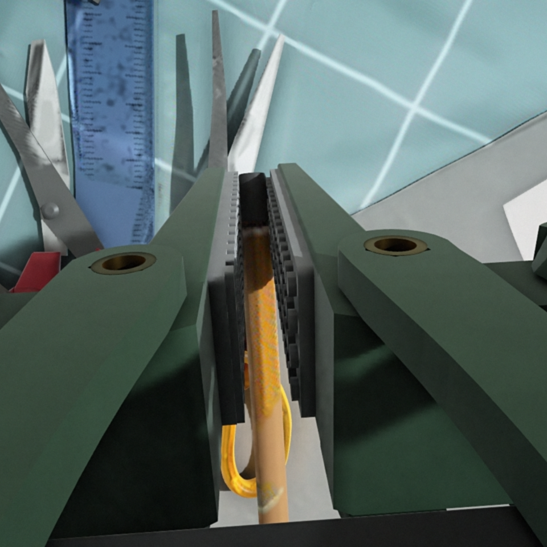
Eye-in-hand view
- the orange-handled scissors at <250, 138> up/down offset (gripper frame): 1.1 cm up.
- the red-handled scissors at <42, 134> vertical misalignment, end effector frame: 1.1 cm up.
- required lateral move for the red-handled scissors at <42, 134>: Left.
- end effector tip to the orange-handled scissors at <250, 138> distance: 6.6 cm.
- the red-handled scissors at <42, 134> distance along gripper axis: 7.6 cm.
